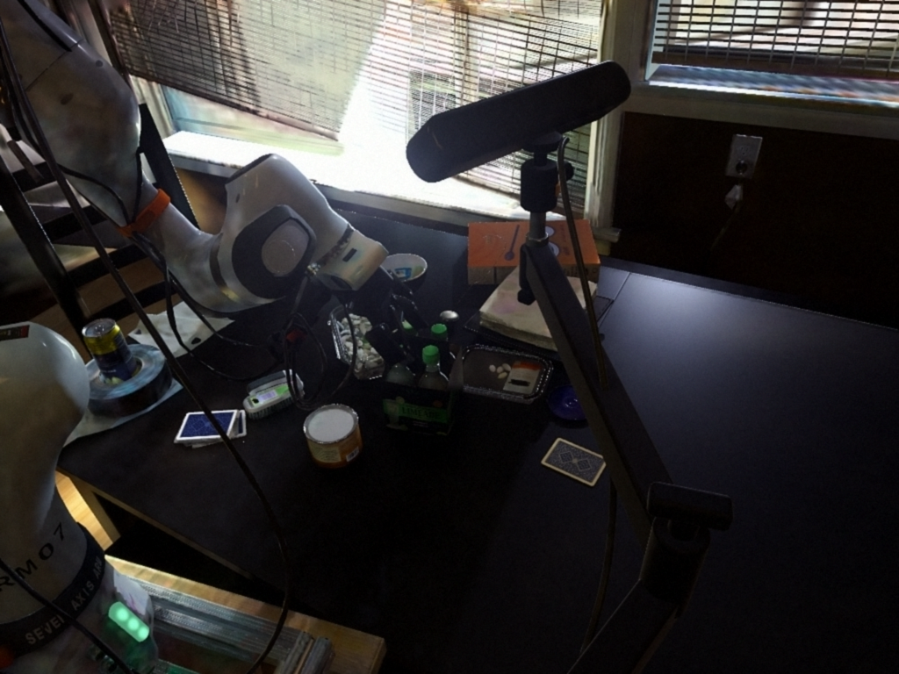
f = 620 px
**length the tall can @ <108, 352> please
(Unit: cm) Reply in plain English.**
The true length of the tall can @ <108, 352>, not its pixel size, is 12 cm.

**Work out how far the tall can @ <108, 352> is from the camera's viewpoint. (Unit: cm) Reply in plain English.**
Along the camera's viewing axis, the tall can @ <108, 352> is 108 cm out.

